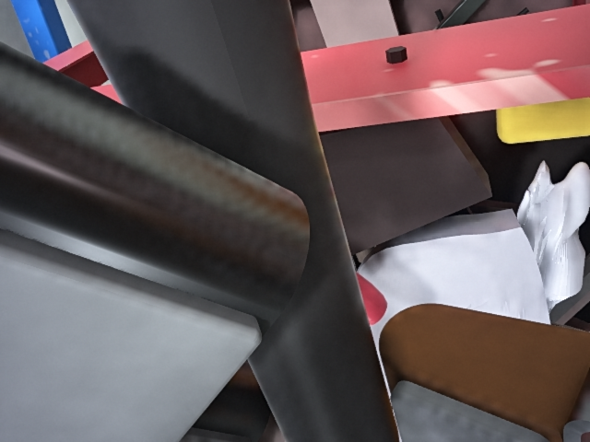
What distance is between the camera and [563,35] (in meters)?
0.183

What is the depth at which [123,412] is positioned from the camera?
4.8 cm

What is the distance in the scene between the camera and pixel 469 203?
19.2cm

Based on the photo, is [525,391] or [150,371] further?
[525,391]

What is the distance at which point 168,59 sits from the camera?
5.8cm

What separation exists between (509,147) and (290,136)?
193mm

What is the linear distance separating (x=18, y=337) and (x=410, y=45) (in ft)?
0.640

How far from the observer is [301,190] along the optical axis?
0.227 feet

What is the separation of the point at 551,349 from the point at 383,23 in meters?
0.365

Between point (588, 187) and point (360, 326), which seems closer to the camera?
point (360, 326)

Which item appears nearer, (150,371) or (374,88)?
(150,371)

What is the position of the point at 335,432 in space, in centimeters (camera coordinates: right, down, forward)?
(0.6, 3.2, 8.7)

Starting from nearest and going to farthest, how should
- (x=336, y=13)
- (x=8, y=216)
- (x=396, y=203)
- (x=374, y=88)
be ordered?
(x=8, y=216)
(x=374, y=88)
(x=396, y=203)
(x=336, y=13)

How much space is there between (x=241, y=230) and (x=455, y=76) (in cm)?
14.1

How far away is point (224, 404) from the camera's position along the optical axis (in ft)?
0.319

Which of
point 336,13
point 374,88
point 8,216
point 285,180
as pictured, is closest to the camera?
point 8,216

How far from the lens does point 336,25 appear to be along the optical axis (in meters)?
0.417

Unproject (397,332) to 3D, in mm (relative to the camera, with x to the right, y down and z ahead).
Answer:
(17, 18, 94)

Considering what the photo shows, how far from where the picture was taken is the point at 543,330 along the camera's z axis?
0.283 ft

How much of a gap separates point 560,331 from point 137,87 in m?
0.068

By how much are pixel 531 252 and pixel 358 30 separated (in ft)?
0.894

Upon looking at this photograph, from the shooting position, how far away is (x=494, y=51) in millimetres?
184

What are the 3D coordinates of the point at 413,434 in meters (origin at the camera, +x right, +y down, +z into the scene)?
(0.018, 0.033, 0.089)
